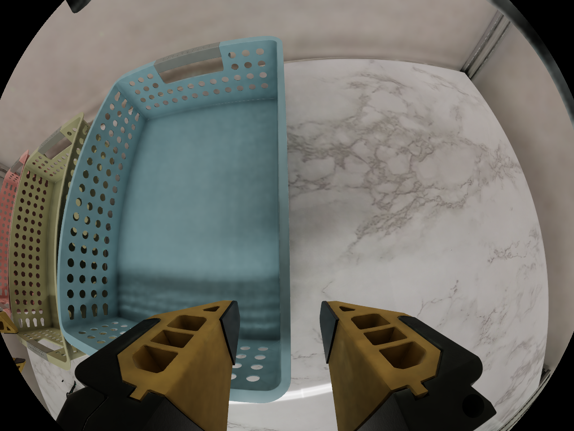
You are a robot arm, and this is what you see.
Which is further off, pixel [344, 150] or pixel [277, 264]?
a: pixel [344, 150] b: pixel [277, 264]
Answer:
a
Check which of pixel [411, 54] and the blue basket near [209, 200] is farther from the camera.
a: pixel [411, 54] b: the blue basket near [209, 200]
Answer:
a
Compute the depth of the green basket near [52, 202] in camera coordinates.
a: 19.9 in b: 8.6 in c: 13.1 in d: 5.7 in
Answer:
b
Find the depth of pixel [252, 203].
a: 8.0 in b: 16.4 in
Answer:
a
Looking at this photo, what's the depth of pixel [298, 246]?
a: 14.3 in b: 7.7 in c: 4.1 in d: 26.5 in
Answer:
b
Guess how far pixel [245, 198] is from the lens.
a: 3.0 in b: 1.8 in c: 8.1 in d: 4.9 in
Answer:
c
